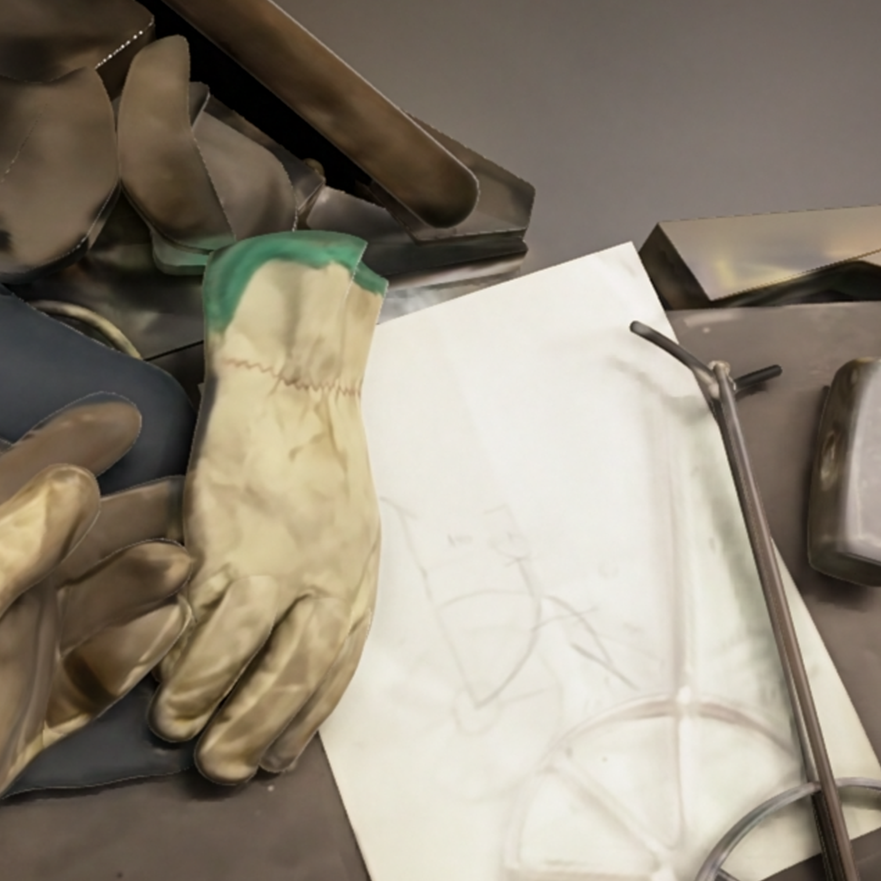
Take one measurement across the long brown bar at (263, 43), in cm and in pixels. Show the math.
Real span: about 3.3 cm
Endpoints: (243, 67), (287, 15)
Apparent span = sqrt((287 - 243)^2 + (67 - 15)^2) = 68 px
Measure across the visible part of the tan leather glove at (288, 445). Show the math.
Real span: about 23.6 cm
Endpoints: (244, 782), (317, 230)
Apparent span = sqrt((317 - 244)^2 + (782 - 230)^2) = 557 px
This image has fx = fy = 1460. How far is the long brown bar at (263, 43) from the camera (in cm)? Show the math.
Depth = focal length * real span / apparent span = 1460 * 3.3 / 68 = 70.9 cm
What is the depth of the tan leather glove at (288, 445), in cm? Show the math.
Depth = focal length * real span / apparent span = 1460 * 23.6 / 557 = 61.9 cm
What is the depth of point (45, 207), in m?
0.654
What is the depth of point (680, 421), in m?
0.704
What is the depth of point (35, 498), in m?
0.541
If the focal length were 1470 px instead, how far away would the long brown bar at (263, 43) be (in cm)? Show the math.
Depth = focal length * real span / apparent span = 1470 * 3.3 / 68 = 71.3 cm
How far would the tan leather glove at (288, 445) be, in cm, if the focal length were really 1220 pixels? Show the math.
Depth = focal length * real span / apparent span = 1220 * 23.6 / 557 = 51.7 cm
